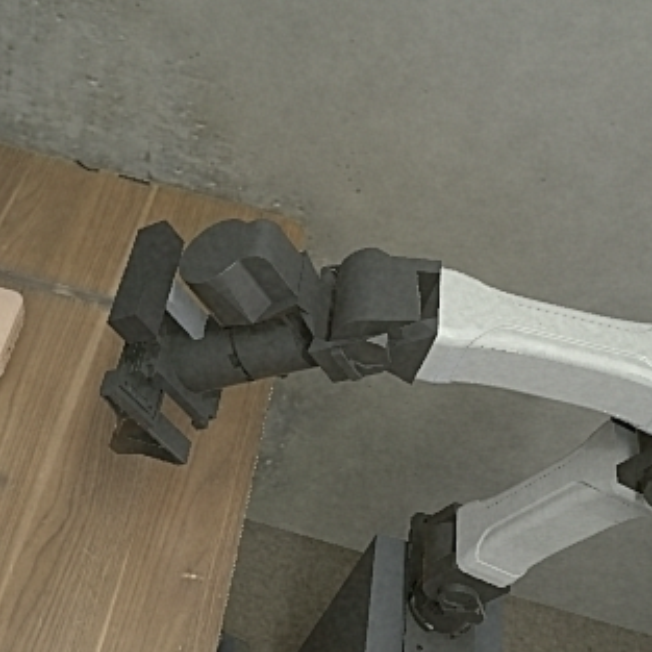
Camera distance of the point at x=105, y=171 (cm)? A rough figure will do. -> 125 centimetres
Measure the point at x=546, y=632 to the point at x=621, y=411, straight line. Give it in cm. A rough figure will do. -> 146 centimetres
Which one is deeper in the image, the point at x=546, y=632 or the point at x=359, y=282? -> the point at x=546, y=632
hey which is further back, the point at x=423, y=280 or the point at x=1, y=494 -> the point at x=1, y=494
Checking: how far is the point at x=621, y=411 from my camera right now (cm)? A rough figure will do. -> 65 centimetres
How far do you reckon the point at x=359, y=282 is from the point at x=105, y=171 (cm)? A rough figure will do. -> 74 centimetres
